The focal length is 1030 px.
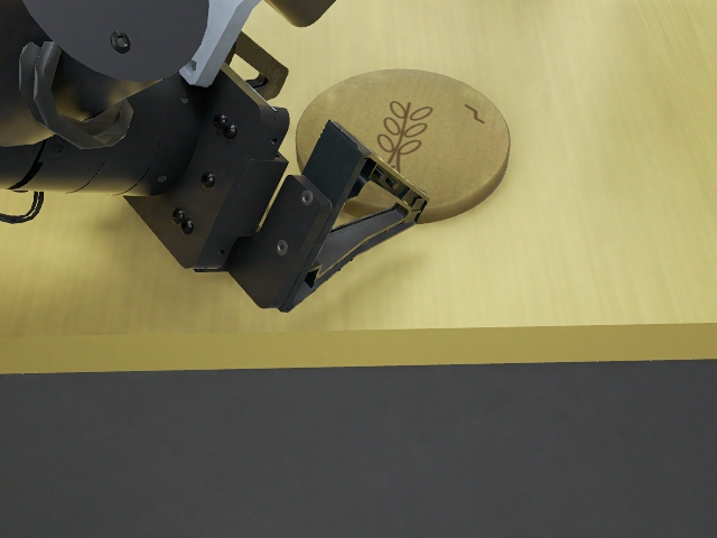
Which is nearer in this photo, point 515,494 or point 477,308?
point 477,308

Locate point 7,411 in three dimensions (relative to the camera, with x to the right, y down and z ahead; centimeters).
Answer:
(-43.3, 17.6, 127.8)

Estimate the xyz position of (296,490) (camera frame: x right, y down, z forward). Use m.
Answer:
(-0.072, 0.257, 1.203)

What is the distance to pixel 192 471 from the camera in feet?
4.006

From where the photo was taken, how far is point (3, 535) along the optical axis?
116.8 centimetres

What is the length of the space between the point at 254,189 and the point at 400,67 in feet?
0.637

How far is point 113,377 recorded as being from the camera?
4.305 feet

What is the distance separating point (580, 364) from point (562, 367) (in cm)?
2.4

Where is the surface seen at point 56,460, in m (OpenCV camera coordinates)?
(-0.359, 0.227, 1.232)

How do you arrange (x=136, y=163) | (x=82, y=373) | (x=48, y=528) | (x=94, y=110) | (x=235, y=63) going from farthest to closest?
(x=82, y=373)
(x=48, y=528)
(x=235, y=63)
(x=136, y=163)
(x=94, y=110)

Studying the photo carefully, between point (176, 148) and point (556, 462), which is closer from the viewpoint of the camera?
point (176, 148)

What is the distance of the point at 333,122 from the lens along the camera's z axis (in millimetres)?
344

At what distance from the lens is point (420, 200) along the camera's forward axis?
0.409 meters

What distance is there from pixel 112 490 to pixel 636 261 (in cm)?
91.2

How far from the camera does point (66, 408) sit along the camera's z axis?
4.203 ft

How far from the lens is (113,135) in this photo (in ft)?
0.876

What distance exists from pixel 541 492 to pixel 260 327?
2.833 ft

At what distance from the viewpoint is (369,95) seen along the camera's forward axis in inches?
19.15

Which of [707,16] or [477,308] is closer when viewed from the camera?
[477,308]

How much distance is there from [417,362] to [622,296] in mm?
87

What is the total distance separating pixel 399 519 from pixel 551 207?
79.2 centimetres

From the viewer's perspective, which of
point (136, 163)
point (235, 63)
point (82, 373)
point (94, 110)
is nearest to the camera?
point (94, 110)

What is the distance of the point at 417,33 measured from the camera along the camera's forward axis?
1.758ft
